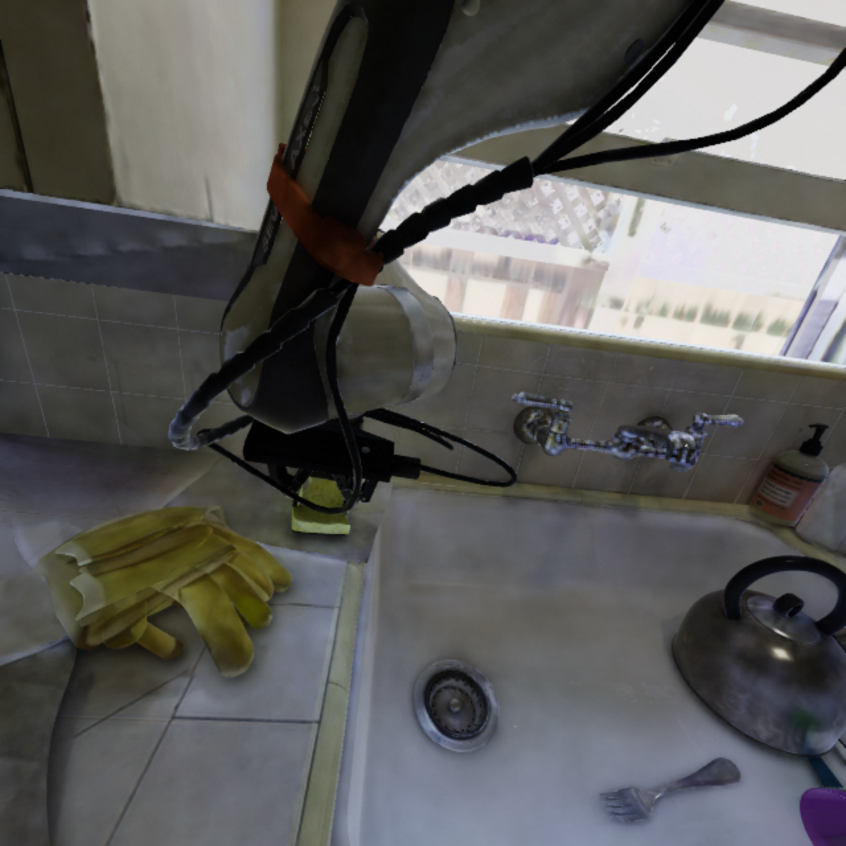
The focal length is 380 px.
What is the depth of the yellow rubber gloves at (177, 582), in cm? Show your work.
Physical size ≈ 23.3 cm
Edge pixels: (44, 556), (269, 600)
Size in pixels = √((269 - 44)² + (600 - 556)²) = 229 px
Distance from the camera = focal length · physical size / size in pixels = 380 · 23.3 / 229 = 38.7 cm
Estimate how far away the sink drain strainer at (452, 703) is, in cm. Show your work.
Physical size ≈ 8.4 cm
Edge pixels: (424, 703), (486, 703)
Size in pixels = 486 - 424 = 62 px
Distance from the camera = focal length · physical size / size in pixels = 380 · 8.4 / 62 = 51.5 cm
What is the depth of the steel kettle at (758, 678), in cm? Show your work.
Physical size ≈ 23.6 cm
Edge pixels: (758, 560), (758, 745)
Size in pixels = 745 - 560 = 185 px
Distance from the camera = focal length · physical size / size in pixels = 380 · 23.6 / 185 = 48.5 cm
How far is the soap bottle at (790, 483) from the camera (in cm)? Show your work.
Physical size ≈ 12.9 cm
Edge pixels: (767, 519), (809, 454)
Size in pixels = √((809 - 767)² + (519 - 454)²) = 77 px
Distance from the camera = focal length · physical size / size in pixels = 380 · 12.9 / 77 = 63.7 cm
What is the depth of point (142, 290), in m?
0.541
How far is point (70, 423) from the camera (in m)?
0.614
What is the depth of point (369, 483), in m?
0.471
